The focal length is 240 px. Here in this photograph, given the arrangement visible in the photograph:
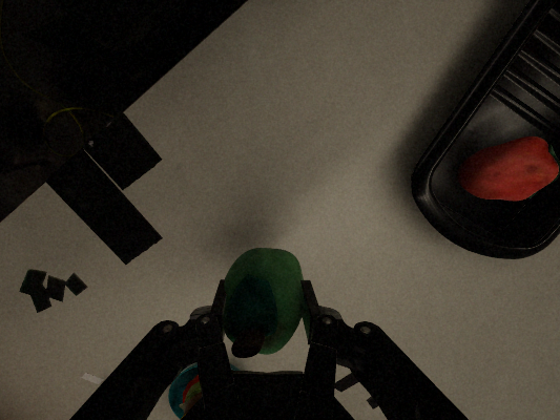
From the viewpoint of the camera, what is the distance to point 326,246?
0.25m

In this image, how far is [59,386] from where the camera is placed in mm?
258

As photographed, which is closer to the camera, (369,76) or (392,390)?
(392,390)

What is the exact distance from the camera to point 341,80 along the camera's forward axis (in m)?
0.21

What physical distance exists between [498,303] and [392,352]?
0.27 meters

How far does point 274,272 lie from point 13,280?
283mm

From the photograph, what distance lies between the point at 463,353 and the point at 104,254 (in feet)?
1.38

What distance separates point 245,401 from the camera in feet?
0.29

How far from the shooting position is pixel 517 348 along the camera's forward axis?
1.015 feet

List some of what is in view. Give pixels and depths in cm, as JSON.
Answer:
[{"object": "green pear", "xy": [261, 284], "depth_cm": 13.9}]

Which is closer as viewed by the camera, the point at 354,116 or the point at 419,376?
the point at 419,376

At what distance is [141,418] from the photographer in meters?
0.09

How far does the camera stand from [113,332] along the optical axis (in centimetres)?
24.7

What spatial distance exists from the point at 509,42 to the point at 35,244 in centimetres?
44.1

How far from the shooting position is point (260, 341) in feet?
0.37

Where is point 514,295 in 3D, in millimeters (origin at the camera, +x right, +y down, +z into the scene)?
(256, 95, 289)

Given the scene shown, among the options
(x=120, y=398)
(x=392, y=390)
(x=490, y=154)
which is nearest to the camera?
(x=120, y=398)

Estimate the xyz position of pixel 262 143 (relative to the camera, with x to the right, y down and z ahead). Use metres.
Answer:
(-0.018, -0.061, 0.216)
